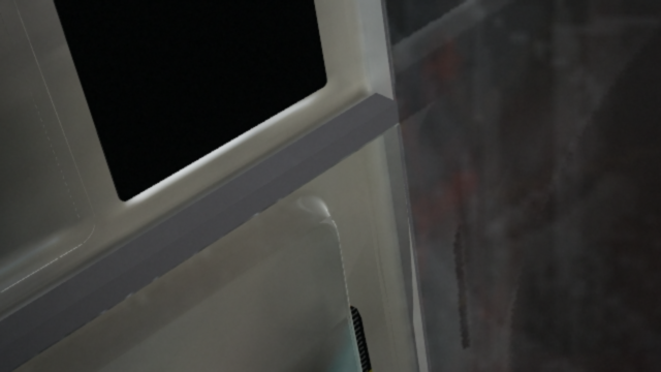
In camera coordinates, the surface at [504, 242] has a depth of 19 in.
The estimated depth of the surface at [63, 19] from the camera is 15 in.
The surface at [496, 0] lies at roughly 16 in from the camera.
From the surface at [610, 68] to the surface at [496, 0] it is 2 in.
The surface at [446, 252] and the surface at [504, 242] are 2 in apart.
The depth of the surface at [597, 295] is 17 in.
